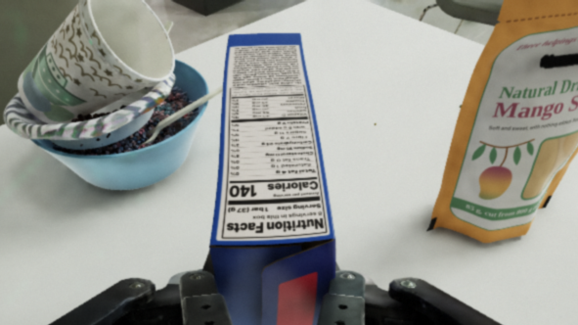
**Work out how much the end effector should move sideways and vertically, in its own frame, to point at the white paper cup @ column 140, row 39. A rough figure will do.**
0.12 m left and 0.12 m up.

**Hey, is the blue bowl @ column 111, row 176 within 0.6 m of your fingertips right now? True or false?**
True.

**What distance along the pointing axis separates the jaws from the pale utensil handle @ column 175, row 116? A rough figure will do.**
0.24 m.

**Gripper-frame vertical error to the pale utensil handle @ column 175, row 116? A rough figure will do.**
0.05 m up.

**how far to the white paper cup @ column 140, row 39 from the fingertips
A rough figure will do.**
0.30 m.

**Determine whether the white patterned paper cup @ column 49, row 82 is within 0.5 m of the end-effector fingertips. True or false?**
True.

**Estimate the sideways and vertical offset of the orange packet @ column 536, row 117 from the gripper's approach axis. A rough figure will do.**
0.19 m right and 0.06 m up.

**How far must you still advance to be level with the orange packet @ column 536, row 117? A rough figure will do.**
0.13 m.

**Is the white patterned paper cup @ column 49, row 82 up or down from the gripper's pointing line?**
Up.

